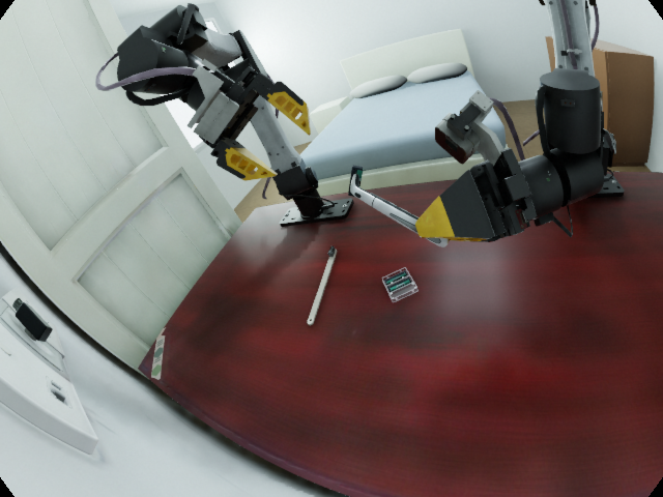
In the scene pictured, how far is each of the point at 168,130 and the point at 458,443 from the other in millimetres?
911

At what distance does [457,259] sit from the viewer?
41.5 cm

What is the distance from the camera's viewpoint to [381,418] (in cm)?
28.4

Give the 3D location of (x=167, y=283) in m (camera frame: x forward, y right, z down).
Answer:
(0.661, -0.447, 0.094)

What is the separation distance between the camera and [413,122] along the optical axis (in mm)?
1672

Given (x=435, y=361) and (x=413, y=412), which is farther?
(x=435, y=361)

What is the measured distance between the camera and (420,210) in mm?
544

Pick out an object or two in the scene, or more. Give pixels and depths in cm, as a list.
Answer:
- razor handle [405,220]: 25.3 cm
- white socket panel [31,331]: 11.5 cm
- clear cartridge pack [396,296]: 41.2 cm

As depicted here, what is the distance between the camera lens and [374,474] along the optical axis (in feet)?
0.767

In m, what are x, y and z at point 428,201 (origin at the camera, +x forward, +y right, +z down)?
(0.556, 0.204, -0.099)

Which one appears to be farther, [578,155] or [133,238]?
[133,238]

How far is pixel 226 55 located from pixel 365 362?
555mm

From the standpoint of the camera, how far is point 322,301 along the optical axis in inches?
18.46

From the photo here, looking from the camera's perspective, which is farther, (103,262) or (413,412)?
(103,262)

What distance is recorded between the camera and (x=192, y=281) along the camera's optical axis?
73.1 cm

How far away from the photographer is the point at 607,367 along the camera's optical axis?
0.187 meters

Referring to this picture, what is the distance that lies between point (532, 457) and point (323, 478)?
235 millimetres

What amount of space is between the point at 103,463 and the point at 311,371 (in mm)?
321
